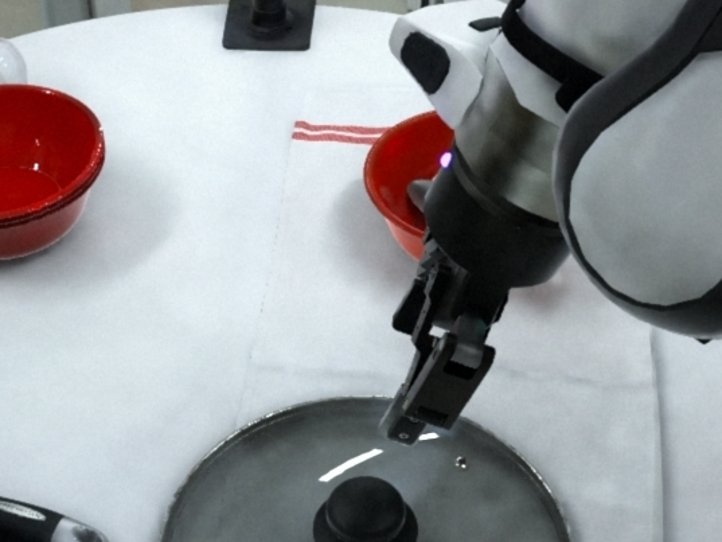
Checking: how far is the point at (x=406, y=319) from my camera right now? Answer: 81.1 cm
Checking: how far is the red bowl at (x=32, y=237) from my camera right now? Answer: 105.1 cm
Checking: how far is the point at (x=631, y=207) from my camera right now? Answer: 49.8 cm
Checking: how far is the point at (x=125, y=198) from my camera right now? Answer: 113.3 cm
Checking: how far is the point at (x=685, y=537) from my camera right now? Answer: 90.1 cm
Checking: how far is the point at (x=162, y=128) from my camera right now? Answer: 119.9 cm
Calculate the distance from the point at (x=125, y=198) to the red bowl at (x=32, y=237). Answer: 10.3 cm
